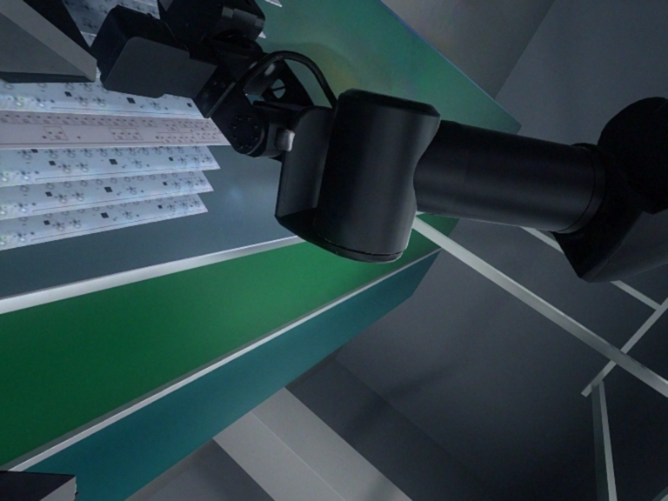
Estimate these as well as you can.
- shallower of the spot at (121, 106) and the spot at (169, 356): the spot at (121, 106)
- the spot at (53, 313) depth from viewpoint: 78.2 centimetres
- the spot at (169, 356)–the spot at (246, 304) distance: 27.6 centimetres
